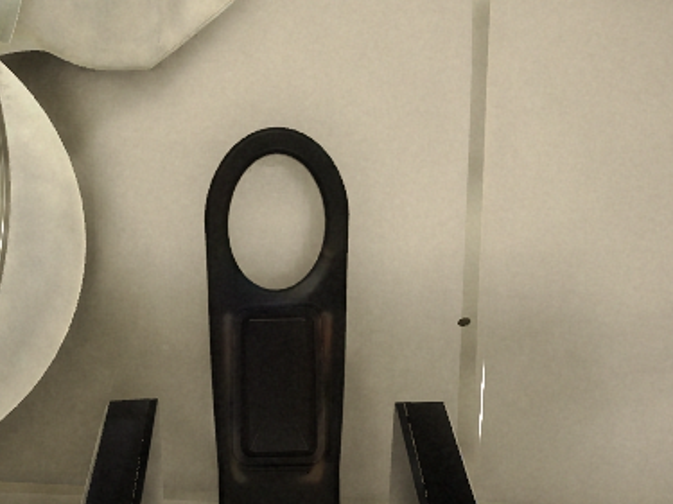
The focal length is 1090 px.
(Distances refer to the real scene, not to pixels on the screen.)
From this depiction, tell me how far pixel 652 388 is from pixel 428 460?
9.5 centimetres

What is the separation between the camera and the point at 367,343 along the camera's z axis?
0.216 m

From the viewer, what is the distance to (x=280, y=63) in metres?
0.218

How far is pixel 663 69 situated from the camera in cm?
22.3

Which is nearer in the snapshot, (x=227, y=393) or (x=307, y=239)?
(x=227, y=393)

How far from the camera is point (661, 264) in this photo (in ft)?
0.726

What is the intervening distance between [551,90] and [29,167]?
11.4 centimetres

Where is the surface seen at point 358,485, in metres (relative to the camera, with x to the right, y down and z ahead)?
(0.004, 0.045, 0.215)

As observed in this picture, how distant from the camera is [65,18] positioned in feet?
0.651

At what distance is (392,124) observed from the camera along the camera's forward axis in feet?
0.719

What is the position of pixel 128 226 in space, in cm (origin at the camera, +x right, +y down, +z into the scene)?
(-4.1, -0.5, 21.4)

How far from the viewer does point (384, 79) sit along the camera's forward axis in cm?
22.0

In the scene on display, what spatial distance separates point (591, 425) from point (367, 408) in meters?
0.044

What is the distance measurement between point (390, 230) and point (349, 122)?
0.91 inches

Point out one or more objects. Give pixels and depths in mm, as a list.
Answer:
- black pan (277, 418): 171 mm

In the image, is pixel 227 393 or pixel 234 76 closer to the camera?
pixel 227 393

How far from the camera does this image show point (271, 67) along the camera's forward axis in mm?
218
